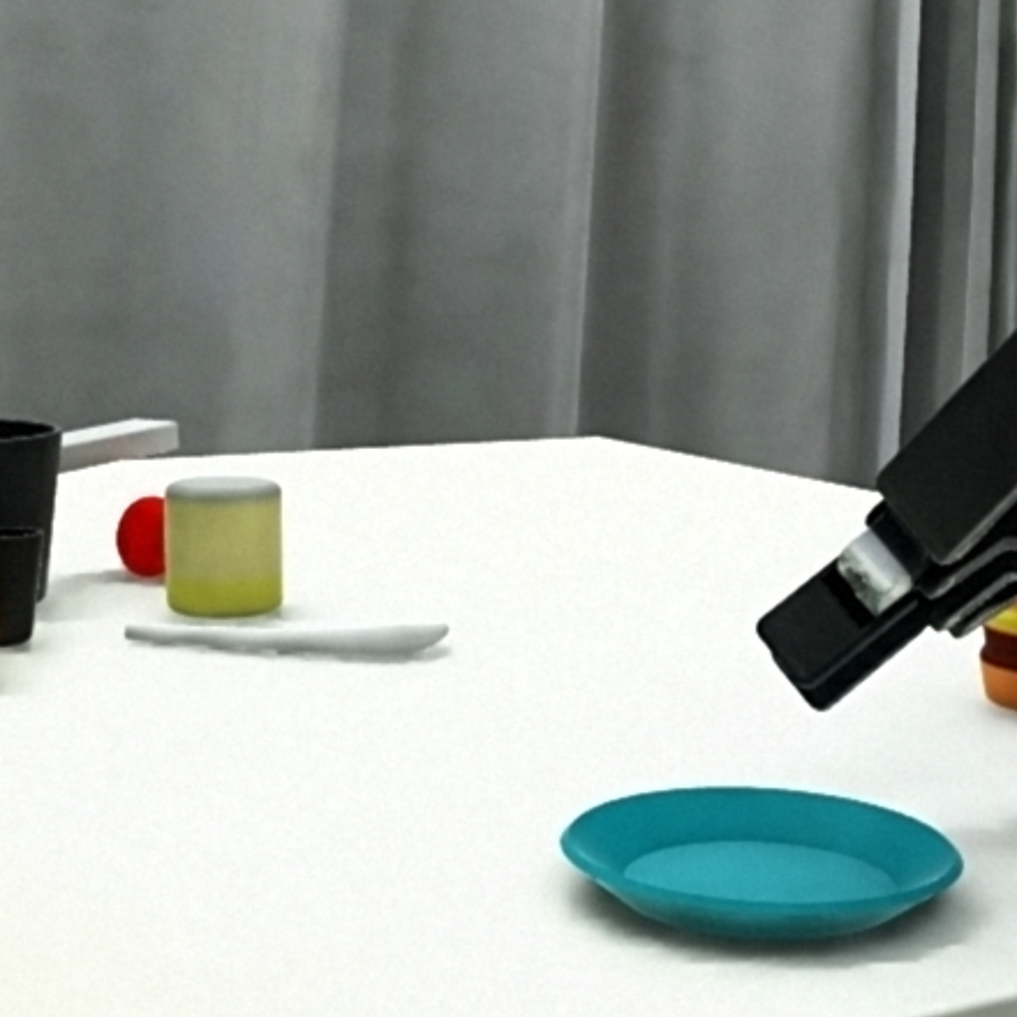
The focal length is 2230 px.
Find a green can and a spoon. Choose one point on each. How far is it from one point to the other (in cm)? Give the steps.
Green can: pixel (236, 574), depth ≈ 85.8 cm
Spoon: pixel (414, 634), depth ≈ 79.6 cm
Gap across the image ≈ 7.5 cm
Depth gap = 85.8 - 79.6 = 6.2 cm
Distance = √(gap across the image² + depth gap²) = √(7.5² + 6.2²) = 9.7 cm
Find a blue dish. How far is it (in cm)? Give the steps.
Location: (740, 844)
Edges: (570, 862), (963, 862)
Apparent size = 963 - 570 = 393 px
Physical size ≈ 9.3 cm
Distance = focal length · physical size / apparent size = 2230 · 9.3 / 393 = 52.8 cm
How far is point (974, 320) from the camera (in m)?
2.473
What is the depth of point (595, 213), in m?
2.419
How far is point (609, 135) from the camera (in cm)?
241.2
